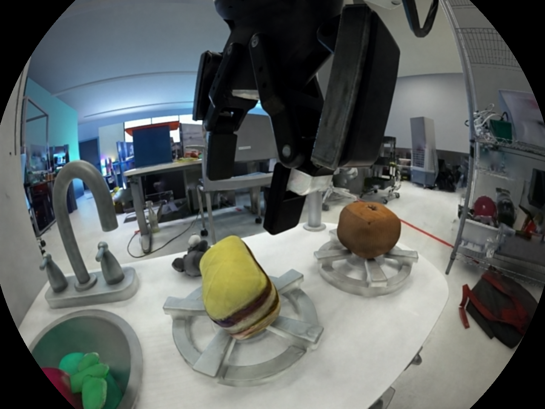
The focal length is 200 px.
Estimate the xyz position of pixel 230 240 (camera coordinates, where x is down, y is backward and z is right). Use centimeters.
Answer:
(3.0, -15.8, -3.4)

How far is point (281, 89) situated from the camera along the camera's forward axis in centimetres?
6.9

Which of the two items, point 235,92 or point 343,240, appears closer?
point 235,92

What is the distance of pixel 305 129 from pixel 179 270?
219 mm

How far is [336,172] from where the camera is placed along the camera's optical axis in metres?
1.76

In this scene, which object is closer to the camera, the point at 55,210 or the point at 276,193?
the point at 276,193

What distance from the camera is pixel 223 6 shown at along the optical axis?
6.4cm

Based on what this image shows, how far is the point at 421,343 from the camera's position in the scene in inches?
3.97

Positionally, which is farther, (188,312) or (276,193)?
(188,312)

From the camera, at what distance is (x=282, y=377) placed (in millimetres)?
100

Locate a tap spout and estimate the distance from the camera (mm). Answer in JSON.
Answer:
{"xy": [104, 212], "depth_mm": 138}

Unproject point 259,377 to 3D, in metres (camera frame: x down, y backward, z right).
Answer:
(0.113, -0.093, -0.009)

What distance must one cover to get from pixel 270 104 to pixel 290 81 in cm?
1.9

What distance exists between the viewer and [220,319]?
0.331 ft

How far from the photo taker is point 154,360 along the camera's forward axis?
103 millimetres

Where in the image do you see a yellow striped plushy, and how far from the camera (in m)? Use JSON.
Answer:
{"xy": [229, 289], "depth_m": 0.108}

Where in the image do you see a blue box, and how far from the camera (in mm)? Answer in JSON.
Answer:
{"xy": [148, 151], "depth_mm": 1094}

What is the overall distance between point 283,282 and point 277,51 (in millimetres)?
179

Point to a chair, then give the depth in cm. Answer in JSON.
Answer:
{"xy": [350, 195], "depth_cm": 193.6}

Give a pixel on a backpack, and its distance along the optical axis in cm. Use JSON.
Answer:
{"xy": [473, 295], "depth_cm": 43.5}

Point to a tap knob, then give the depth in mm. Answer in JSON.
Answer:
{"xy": [112, 266], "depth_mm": 169}

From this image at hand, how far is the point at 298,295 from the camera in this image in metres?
0.18

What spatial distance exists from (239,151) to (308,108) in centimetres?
97.1
